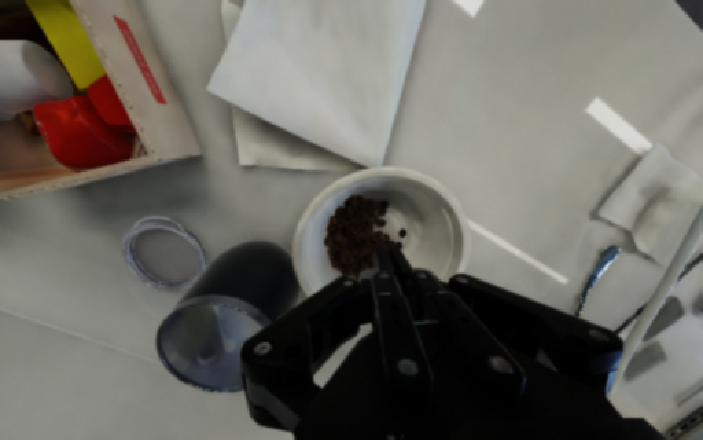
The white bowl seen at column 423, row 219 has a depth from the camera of 25 cm.
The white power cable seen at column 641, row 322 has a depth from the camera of 24 cm.
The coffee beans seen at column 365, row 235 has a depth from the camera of 25 cm.
